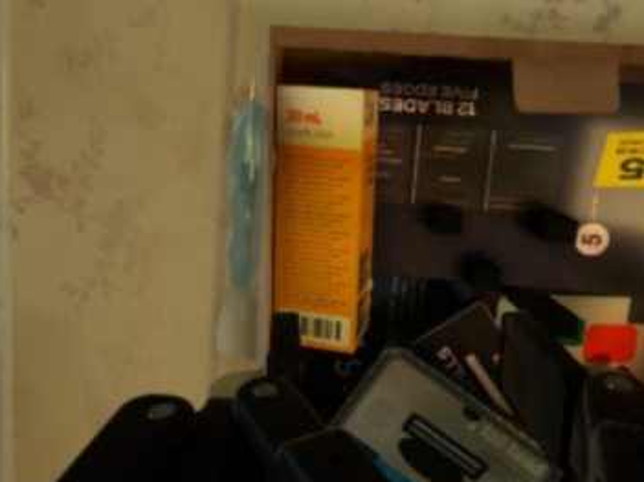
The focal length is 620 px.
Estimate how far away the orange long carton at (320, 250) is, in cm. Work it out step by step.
Physical span ≈ 13.2 cm
Edges: (316, 348), (328, 88)
Apparent span = √((328 - 316)² + (348 - 88)²) = 260 px
Distance from the camera = focal length × physical span / apparent span = 620 × 13.2 / 260 = 31.5 cm
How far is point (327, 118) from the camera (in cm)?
29.5
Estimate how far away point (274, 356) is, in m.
0.136
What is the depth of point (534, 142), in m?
0.337
